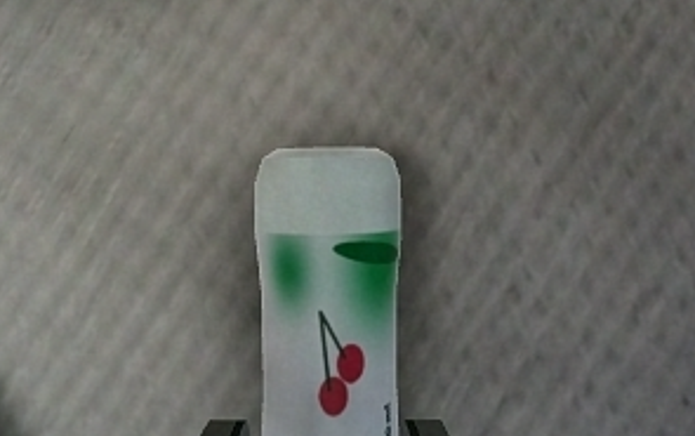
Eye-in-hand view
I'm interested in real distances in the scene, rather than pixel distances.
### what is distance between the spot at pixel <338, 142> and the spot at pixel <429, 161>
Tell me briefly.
Close to 1 inch.

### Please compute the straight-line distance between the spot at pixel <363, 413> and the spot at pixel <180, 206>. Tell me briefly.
Roughly 3 inches.

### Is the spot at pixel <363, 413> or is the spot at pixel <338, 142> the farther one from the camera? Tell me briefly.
The spot at pixel <338, 142> is further.

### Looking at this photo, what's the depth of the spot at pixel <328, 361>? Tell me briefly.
Looks like 6 inches.

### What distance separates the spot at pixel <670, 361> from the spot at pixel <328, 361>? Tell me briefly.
About 4 inches.

